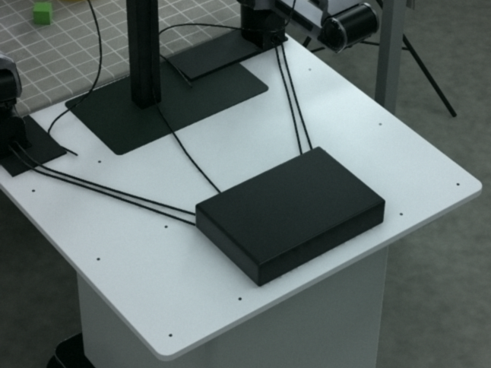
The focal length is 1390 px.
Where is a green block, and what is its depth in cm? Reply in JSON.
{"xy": [39, 8], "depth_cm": 288.5}
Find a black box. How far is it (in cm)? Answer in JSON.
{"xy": [288, 217], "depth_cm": 240.0}
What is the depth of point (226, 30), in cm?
290.6
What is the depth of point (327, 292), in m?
2.552
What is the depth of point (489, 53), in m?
4.175
